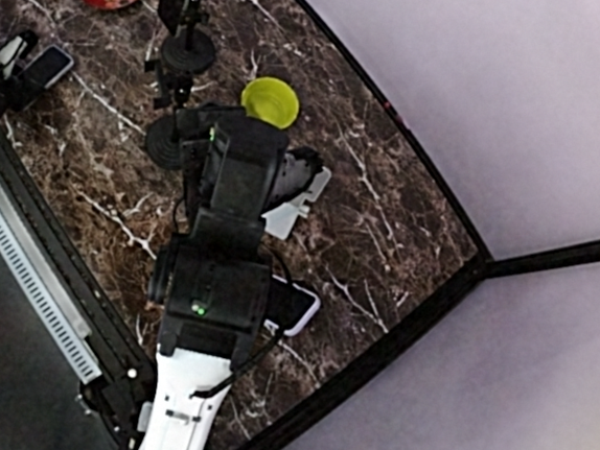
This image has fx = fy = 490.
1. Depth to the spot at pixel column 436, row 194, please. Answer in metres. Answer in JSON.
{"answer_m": 1.06}
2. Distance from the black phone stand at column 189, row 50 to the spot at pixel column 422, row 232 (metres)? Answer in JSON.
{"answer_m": 0.62}
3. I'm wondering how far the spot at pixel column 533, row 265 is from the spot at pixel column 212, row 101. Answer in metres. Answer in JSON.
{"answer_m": 0.76}
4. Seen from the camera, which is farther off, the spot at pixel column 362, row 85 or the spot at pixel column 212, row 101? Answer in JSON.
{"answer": "spot at pixel column 362, row 85"}
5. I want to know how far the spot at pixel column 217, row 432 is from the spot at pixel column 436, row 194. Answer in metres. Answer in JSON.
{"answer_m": 0.67}
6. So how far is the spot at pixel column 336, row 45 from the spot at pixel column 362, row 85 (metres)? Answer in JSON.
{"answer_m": 0.13}
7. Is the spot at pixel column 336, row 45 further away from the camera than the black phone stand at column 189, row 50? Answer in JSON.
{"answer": true}
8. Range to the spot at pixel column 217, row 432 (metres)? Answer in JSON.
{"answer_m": 0.85}
